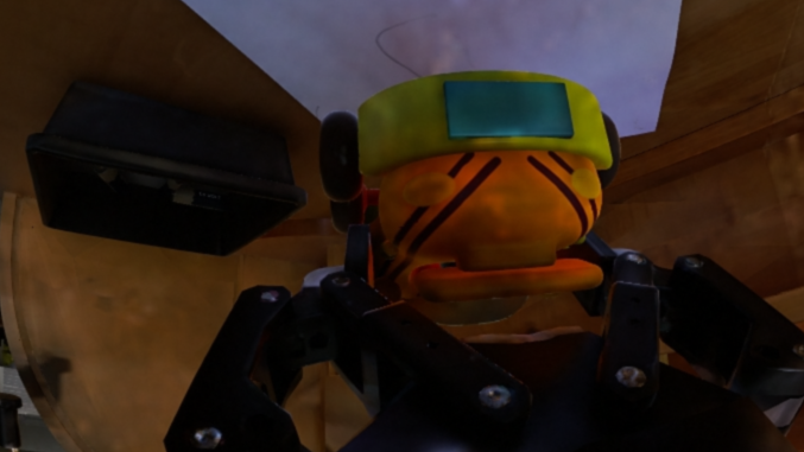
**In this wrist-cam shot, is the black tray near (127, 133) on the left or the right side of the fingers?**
Should be left.

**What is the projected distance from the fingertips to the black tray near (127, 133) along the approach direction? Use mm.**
It's 75 mm.

